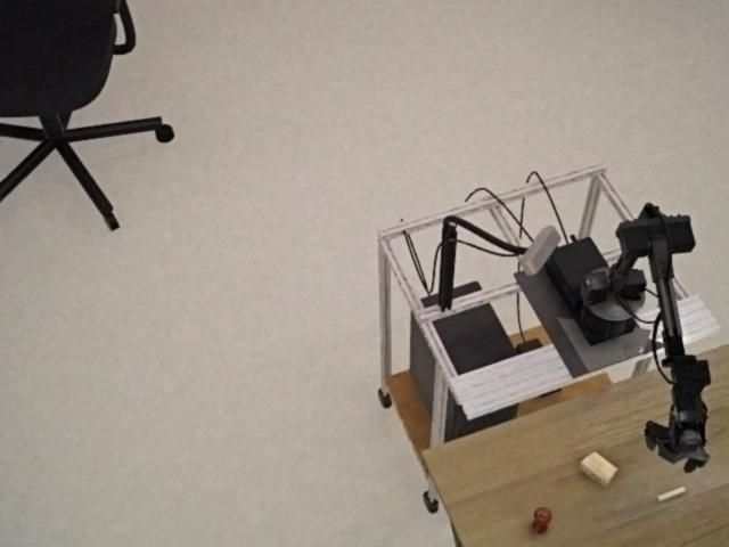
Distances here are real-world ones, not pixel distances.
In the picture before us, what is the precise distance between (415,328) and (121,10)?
3.854 feet

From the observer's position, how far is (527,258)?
58.78 inches

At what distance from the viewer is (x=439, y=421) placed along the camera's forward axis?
2.013 meters

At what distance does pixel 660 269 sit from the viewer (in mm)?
1462

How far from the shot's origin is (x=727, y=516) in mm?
1619

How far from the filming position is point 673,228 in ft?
4.861

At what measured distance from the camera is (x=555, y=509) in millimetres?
1633

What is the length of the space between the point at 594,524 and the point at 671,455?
215 millimetres

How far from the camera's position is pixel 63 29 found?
8.973 ft

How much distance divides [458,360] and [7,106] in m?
1.355

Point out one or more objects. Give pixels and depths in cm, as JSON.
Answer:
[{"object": "light wooden block", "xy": [598, 465], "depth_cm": 164.5}]

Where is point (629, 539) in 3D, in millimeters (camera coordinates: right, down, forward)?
(420, 421, 1600)

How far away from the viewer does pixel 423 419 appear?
235.0 cm

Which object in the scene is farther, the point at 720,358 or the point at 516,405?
the point at 516,405

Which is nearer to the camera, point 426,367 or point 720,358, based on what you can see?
point 720,358

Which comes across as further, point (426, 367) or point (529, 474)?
point (426, 367)

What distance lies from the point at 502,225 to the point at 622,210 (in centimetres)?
24.5

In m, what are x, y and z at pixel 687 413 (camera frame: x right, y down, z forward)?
(0.448, 0.194, 1.402)
